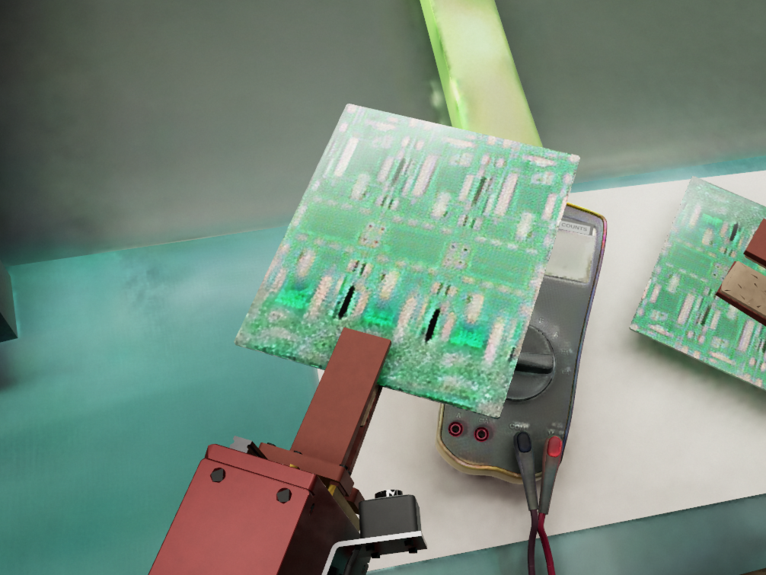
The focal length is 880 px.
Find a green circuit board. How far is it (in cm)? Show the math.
Location: (400, 213)
Edges: (292, 217), (539, 288)
Apparent size = sqrt((539 - 292)^2 + (288 - 217)^2) = 257 px
Real size ≈ 13.1 cm
Depth = focal length * real size / apparent size = 880 * 13.1 / 257 = 44.9 cm
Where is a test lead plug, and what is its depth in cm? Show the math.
Location: (520, 448)
Edges: (521, 431), (532, 509)
Apparent size = sqrt((532 - 521)^2 + (509 - 431)^2) = 79 px
Real size ≈ 4.5 cm
Depth = focal length * real size / apparent size = 880 * 4.5 / 79 = 50.1 cm
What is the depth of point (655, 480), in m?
0.57
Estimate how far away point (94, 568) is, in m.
0.50
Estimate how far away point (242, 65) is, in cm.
72.5
